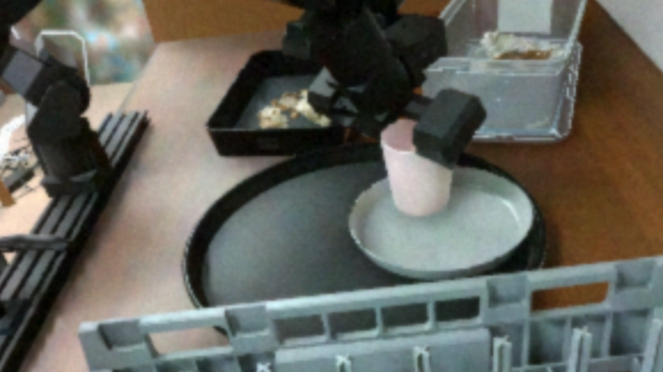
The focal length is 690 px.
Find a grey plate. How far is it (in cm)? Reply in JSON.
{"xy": [496, 221], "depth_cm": 70.7}
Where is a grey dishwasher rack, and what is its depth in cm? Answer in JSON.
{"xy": [554, 347], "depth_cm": 53.9}
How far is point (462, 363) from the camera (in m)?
0.524
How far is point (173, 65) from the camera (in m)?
1.187
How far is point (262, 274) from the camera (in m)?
0.682
